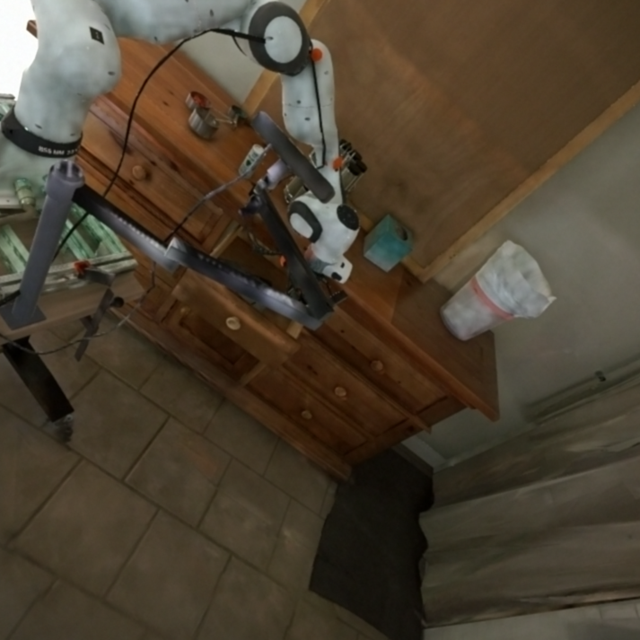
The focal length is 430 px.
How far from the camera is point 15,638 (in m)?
1.122

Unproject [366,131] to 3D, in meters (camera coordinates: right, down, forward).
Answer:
(0.156, -0.629, 1.451)

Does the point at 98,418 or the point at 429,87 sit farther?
the point at 98,418

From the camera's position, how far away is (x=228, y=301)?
3.997 ft

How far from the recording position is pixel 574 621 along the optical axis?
4.631 ft

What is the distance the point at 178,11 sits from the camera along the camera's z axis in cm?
71.4

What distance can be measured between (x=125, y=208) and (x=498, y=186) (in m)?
1.244

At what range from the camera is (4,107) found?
97.8 cm

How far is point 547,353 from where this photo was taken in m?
1.874

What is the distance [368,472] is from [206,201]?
151.2 centimetres

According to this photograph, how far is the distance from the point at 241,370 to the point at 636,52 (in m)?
1.620

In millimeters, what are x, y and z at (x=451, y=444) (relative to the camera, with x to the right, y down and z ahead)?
(720, 681, 2367)

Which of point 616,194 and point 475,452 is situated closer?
point 616,194

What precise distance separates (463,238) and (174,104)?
41.21 inches

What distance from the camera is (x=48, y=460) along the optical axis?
1.380m

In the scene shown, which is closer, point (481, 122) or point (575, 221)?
point (481, 122)

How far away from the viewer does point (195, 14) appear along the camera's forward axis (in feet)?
2.387
